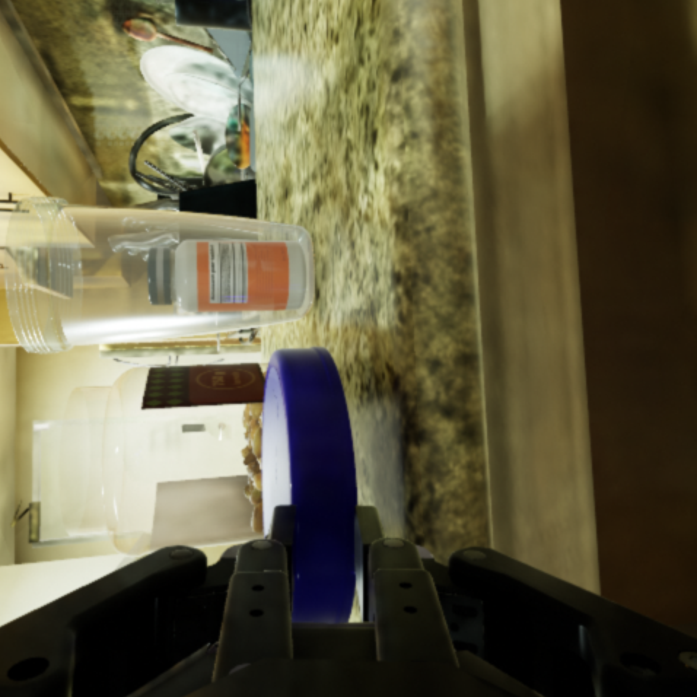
How far off is the clear plastic container located at column 143, row 263 from whoever took this picture, in mm?

316 millimetres.

How far does the camera sit from point column 149, row 623, in mm?

129 millimetres.

Does point column 334, row 13 appear closer to the camera than point column 365, row 91 in this picture?

No.

Looking at this photo, what's the depth of point column 527, row 675, in mm?

127 millimetres.

how far away is point column 31, row 646 from the camera in this shot
(Unit: mm)

91 millimetres.

Depth of point column 287, row 438 from the viewer, in mm?

187 millimetres.

What depth would a depth sensor at the camera report for point column 250, row 384, in mm?

406 millimetres.

Between the clear plastic container located at column 143, row 263 and point column 31, row 646, how far is it, in mm?

257 millimetres.

